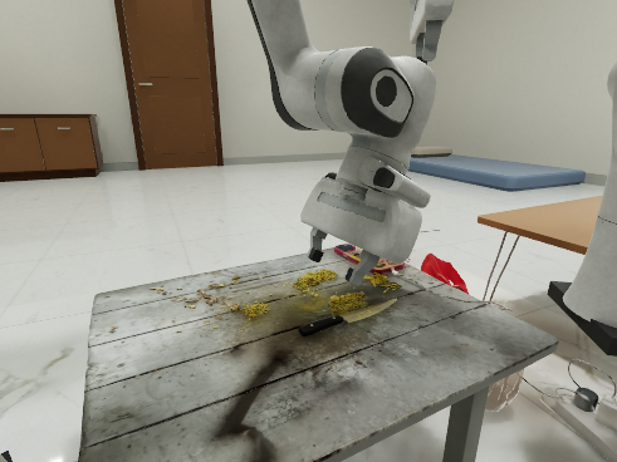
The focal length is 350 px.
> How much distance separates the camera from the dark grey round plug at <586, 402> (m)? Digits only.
0.713
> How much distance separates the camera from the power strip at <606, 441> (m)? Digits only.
0.653
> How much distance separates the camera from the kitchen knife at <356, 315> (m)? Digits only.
0.544
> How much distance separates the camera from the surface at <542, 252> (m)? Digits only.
1.645
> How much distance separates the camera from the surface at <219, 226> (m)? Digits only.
2.058
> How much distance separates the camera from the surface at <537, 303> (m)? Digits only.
1.200
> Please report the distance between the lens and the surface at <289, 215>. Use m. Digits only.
2.293
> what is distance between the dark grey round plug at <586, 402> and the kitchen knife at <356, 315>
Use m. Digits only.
0.556
